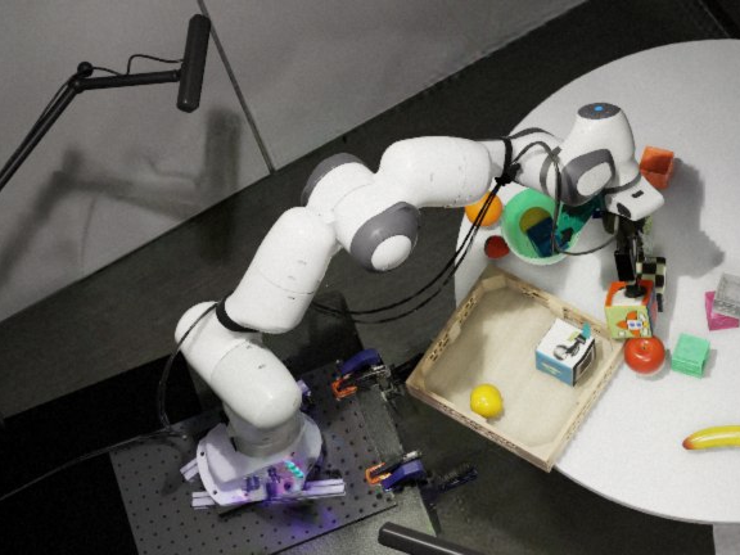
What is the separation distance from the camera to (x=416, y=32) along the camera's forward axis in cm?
419.0

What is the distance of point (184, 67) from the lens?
2.917 metres

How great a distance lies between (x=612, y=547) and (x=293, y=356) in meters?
0.964

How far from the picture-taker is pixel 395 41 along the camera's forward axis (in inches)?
164.41

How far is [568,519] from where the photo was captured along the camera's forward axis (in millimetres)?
3834

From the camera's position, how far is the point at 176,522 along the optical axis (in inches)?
122.49

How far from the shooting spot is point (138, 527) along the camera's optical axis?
122.77 inches

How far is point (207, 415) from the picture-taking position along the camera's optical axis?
320.0 centimetres

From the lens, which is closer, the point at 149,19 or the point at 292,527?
the point at 292,527

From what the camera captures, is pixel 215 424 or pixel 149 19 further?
pixel 149 19

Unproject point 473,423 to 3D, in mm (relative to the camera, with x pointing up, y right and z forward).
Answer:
(-260, 185, 3139)

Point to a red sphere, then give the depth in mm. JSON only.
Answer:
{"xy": [650, 351], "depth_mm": 3104}

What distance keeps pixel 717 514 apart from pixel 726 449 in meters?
0.122

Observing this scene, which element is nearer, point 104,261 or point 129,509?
point 129,509

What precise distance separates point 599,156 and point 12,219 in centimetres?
164.3

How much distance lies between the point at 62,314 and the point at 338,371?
130.0 cm

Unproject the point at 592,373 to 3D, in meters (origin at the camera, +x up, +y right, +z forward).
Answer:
(-0.173, 0.403, 3.179)

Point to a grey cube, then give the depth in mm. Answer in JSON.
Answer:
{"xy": [727, 299], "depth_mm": 3089}

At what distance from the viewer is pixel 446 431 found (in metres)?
3.977

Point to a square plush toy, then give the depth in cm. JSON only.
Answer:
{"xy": [619, 319], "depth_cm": 309.6}

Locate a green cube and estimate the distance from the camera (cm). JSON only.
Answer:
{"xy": [691, 356], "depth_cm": 311.1}
